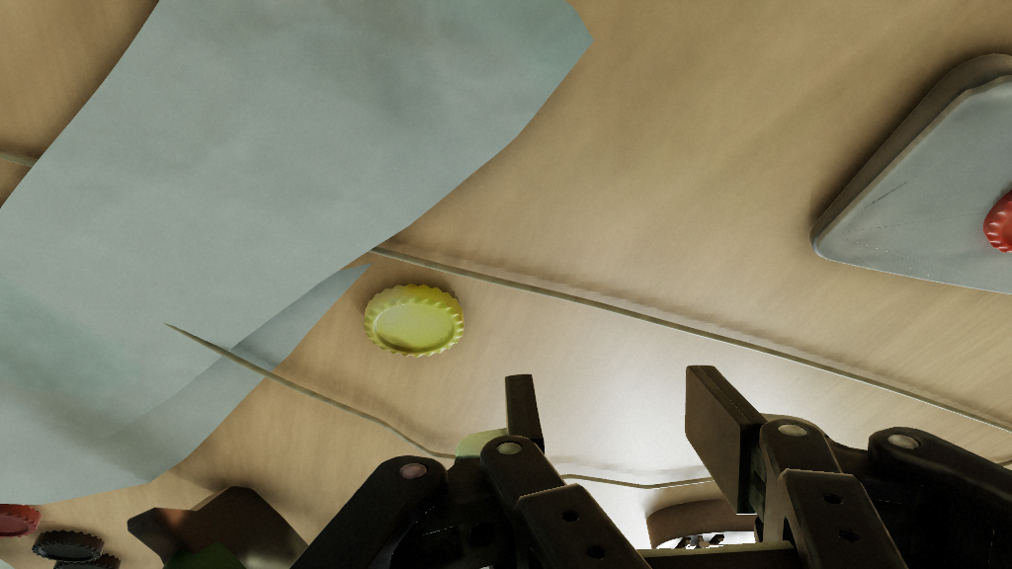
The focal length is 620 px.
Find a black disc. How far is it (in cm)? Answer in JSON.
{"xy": [48, 547], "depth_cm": 32.5}
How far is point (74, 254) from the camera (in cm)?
16.8
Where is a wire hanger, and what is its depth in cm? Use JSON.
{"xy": [650, 320], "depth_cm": 20.7}
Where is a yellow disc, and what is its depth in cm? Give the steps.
Position in the image: (425, 321)
Edge pixels: (364, 316), (463, 324)
Size in the image = √((463 − 364)² + (324 − 316)²) = 99 px
Physical size ≈ 3.1 cm
Depth = focal length × physical size / size in the image = 620 × 3.1 / 99 = 19.4 cm
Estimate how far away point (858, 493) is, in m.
0.095
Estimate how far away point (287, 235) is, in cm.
16.2
